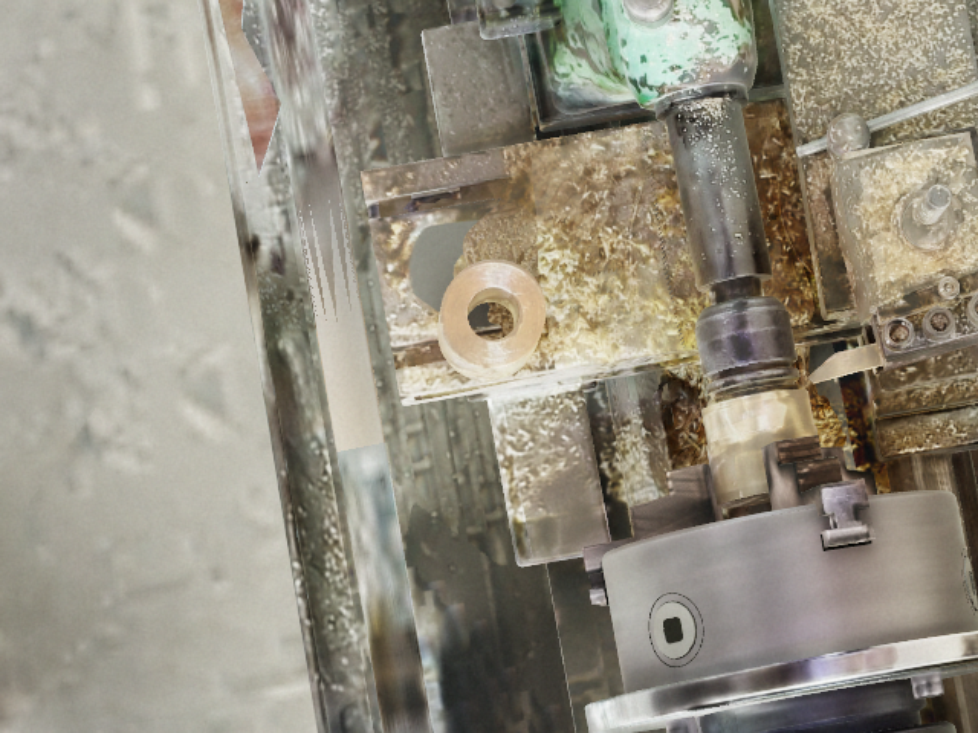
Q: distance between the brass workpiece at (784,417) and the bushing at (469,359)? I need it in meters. ~0.16 m
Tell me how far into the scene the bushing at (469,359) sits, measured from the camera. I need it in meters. ~1.68 m
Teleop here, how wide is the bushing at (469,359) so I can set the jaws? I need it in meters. ~0.05 m
